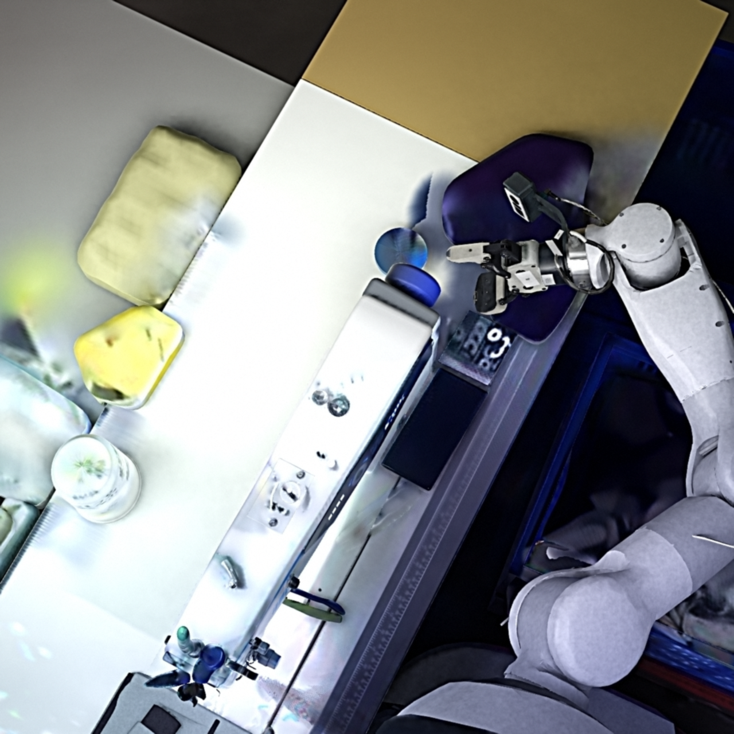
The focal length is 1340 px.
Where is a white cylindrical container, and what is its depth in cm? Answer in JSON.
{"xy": [88, 467], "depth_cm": 170.9}
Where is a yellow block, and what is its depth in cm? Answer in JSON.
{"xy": [125, 375], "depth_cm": 185.2}
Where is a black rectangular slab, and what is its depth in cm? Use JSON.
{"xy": [440, 407], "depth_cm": 187.0}
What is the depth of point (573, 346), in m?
2.58
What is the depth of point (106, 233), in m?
1.93
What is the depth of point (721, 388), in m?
1.59
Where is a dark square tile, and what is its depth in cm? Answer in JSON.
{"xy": [483, 350], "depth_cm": 189.6}
